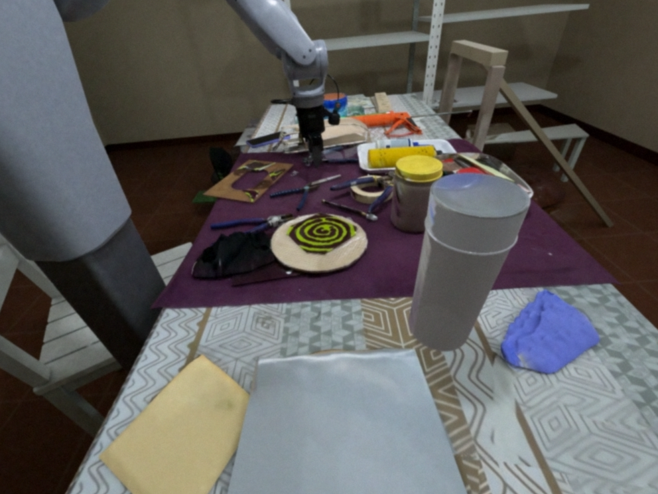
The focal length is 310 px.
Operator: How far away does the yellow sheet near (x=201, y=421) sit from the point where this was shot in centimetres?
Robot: ~38.9 cm
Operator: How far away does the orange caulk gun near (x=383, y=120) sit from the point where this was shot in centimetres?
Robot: ~116.4 cm
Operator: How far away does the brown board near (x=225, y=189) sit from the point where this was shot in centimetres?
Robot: ~85.3 cm
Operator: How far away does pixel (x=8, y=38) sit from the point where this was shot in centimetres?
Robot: ~31.0 cm
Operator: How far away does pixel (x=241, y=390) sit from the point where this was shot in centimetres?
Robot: ~41.6 cm
